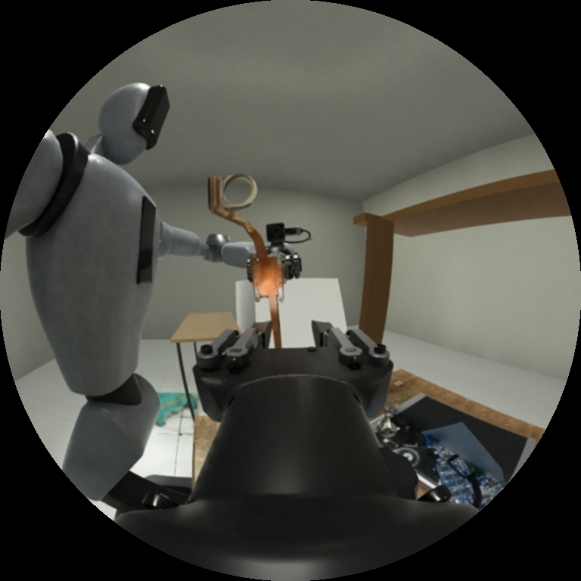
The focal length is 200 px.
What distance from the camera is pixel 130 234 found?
8.15 inches

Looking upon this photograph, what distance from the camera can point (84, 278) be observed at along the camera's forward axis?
141mm

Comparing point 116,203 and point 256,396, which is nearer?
point 256,396

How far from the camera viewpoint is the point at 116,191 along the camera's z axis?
16.3cm

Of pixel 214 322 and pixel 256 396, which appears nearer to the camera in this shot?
pixel 256 396

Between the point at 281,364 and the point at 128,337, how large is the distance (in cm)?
30.2

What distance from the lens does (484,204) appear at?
7.77 inches

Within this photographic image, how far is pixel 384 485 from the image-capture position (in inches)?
0.78

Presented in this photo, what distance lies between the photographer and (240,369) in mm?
81

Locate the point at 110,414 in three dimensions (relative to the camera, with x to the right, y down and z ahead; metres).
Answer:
(-0.285, 0.196, 0.181)

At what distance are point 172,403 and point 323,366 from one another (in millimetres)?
1582

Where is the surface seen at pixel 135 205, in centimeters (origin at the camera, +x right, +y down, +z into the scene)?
(-22.4, -12.3, 21.1)

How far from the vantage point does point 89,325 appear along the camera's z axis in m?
0.157

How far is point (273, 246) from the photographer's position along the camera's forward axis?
17.61 inches

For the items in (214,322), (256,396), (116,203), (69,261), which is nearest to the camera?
(256,396)

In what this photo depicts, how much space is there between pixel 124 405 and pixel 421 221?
2.242 feet

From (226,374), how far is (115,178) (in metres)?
0.273
